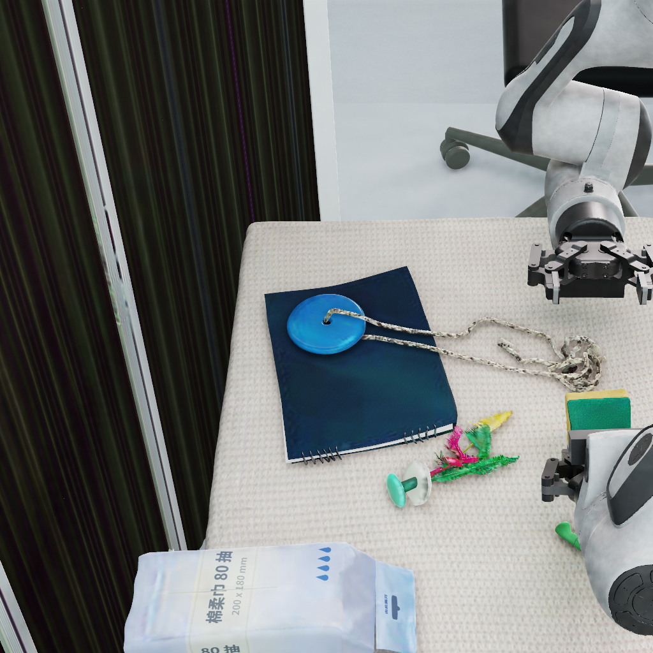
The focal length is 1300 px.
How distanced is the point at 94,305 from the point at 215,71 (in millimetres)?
457

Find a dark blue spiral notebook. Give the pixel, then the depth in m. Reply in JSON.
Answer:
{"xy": [330, 417], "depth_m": 1.587}

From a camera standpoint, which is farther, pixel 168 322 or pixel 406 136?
pixel 406 136

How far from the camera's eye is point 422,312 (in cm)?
169.7

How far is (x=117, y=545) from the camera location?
1.925m

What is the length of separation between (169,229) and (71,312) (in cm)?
32.6

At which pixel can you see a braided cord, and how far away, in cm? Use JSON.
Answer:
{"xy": [566, 374], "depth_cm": 161.4}

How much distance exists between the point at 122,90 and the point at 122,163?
101 mm

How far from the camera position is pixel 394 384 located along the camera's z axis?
1.621 m

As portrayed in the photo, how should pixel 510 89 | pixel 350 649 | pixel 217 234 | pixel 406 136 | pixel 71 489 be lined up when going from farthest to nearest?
1. pixel 406 136
2. pixel 217 234
3. pixel 71 489
4. pixel 510 89
5. pixel 350 649

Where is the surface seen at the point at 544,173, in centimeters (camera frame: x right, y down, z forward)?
(51.8, -36.4, 308.2)

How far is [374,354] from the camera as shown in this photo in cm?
165.8

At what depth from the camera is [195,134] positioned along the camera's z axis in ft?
6.436

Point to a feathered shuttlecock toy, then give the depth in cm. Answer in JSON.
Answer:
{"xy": [414, 470], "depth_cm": 150.1}

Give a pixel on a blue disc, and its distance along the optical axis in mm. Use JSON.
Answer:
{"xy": [306, 315], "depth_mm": 1689}

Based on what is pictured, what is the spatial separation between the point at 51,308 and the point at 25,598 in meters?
0.349

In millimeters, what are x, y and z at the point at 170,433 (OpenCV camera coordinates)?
(-255, 176, 2119)

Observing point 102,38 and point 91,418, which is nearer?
point 102,38

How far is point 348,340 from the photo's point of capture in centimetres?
165.6

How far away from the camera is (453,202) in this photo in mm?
3024

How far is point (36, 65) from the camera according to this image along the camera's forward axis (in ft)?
4.844
